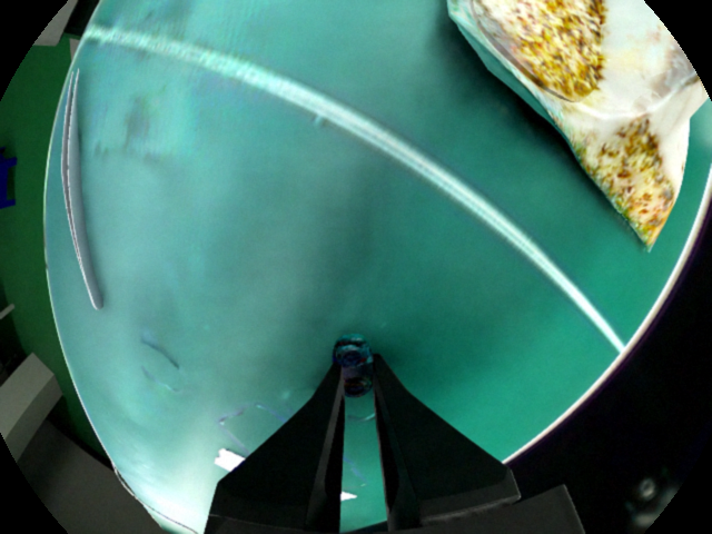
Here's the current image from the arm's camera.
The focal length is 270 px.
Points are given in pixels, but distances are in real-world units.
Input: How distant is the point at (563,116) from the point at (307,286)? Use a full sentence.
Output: The straight-line distance between the point at (307,286) and the point at (563,116) is 0.101 m.
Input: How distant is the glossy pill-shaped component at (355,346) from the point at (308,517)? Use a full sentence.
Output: The straight-line distance between the point at (308,517) and the glossy pill-shaped component at (355,346) is 0.067 m.
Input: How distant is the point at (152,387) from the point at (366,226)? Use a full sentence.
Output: The straight-line distance between the point at (366,226) and the point at (152,387) is 0.158 m.
